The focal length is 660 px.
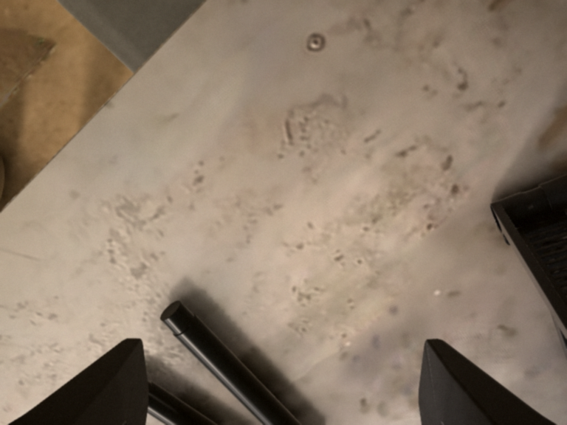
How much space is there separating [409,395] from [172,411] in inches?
5.90

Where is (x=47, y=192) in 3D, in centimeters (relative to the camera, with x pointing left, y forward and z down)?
(12.8, 35.7, -1.1)

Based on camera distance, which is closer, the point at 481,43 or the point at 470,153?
the point at 481,43

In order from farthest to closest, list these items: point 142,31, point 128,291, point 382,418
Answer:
1. point 142,31
2. point 382,418
3. point 128,291

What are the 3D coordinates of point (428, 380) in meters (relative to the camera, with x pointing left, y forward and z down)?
(-0.025, 0.111, 0.028)

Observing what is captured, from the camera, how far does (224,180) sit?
0.352 m

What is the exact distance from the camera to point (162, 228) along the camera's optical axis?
1.201 ft

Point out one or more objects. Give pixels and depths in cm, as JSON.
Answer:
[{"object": "long black rod", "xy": [232, 377], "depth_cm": 39.1}]

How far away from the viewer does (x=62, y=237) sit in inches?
14.55

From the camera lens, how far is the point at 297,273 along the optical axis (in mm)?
378

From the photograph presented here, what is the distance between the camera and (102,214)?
363mm

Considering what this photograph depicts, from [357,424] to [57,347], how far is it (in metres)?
0.198

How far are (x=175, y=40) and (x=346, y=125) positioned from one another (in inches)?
3.75

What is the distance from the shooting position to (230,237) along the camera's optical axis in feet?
1.208

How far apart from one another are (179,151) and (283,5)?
9.2 centimetres

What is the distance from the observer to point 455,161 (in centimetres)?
34.6

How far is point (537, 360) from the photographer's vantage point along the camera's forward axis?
1.328ft

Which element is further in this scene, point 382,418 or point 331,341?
point 382,418
